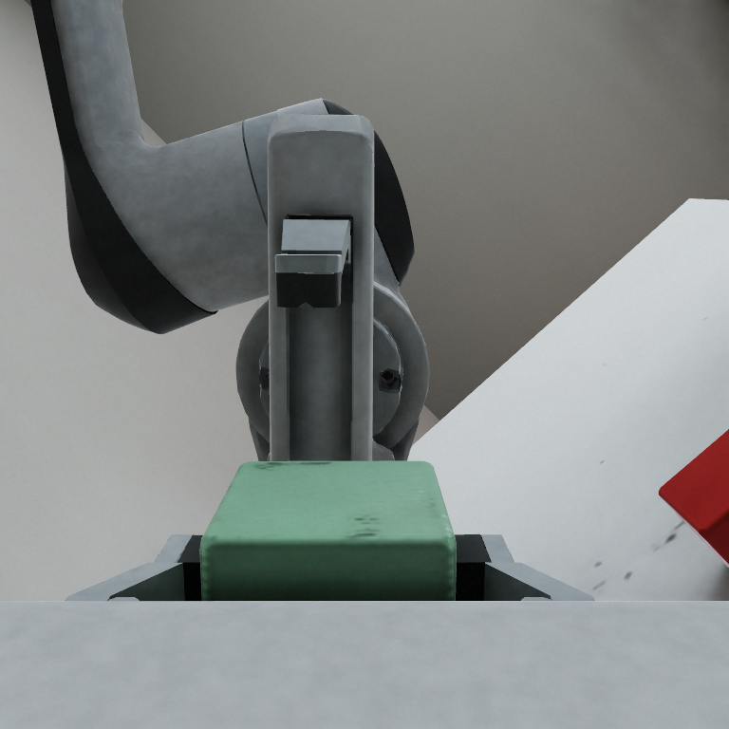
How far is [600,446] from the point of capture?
0.511 metres

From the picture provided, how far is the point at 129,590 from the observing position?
0.138 meters

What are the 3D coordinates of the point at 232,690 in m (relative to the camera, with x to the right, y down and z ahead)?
(-0.017, 0.043, 0.095)

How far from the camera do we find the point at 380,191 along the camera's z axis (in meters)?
0.374

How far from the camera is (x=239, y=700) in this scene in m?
0.092

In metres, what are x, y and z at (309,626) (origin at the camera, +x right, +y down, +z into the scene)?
(-0.008, 0.040, 0.109)

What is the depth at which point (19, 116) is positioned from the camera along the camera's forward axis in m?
1.676

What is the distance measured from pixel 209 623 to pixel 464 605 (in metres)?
0.040

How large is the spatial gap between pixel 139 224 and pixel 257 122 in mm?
82

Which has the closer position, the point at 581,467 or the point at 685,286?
the point at 581,467

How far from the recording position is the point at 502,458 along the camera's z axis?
63.5cm

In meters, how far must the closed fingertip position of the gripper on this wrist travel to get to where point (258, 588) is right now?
0.041

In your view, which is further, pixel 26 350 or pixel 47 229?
pixel 47 229

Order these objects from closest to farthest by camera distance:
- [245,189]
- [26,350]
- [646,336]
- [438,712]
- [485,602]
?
[438,712] < [485,602] < [245,189] < [646,336] < [26,350]

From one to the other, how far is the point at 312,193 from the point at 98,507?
75.1cm

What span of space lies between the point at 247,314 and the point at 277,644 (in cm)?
184.2

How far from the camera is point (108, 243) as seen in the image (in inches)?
14.38

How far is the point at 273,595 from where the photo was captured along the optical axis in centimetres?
13.2

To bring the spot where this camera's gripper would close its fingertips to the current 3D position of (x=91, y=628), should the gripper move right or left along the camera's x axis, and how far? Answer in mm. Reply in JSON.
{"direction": "left", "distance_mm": 35}

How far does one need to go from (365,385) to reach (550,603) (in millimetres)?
140

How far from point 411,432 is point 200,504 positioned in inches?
31.45

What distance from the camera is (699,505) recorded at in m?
0.291

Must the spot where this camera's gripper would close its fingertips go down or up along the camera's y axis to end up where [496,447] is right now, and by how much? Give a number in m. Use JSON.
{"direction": "down", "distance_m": 0.030}

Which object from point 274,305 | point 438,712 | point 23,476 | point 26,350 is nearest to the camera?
point 438,712

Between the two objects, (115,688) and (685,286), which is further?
(685,286)

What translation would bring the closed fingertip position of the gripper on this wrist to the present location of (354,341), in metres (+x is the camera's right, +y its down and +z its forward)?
(0.003, -0.055, 0.076)

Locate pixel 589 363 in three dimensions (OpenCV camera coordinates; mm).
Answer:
(204, -1, 653)
